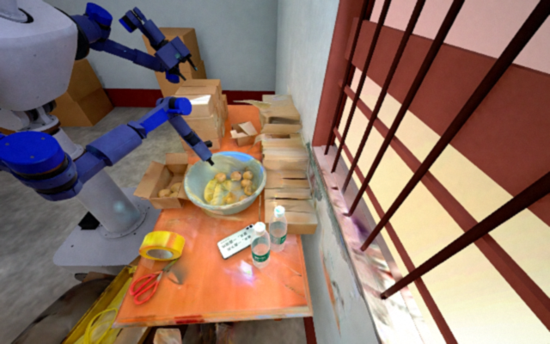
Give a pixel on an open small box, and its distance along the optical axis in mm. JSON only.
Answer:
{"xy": [245, 136], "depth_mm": 1138}

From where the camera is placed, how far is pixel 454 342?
0.946 ft

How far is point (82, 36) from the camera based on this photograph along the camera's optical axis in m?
0.719

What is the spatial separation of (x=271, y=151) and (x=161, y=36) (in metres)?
0.745

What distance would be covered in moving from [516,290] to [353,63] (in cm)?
56.3

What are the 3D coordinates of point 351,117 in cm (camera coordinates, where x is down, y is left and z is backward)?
(-16.2, -22.6, -57.7)

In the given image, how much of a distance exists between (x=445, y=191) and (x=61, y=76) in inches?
44.76

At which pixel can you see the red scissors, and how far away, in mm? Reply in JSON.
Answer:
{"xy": [136, 297], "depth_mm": 591}

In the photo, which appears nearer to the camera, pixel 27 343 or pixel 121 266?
pixel 27 343

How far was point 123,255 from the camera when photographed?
106.1cm

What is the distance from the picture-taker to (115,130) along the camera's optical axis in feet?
1.552

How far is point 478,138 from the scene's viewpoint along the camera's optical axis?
0.799ft

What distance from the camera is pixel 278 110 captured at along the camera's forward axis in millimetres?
1064

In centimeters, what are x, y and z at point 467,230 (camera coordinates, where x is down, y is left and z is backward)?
(7.7, -25.6, -26.0)

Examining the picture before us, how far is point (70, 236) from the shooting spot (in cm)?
113.3

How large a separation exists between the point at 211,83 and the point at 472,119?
1.179 metres

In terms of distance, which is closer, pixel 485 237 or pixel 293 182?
pixel 485 237

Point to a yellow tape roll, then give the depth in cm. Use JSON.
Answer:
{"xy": [156, 240], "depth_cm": 61.0}

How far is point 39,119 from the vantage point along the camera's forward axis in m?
0.730

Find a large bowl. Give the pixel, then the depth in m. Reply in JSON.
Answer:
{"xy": [197, 190], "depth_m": 0.845}

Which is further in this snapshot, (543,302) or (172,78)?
(172,78)
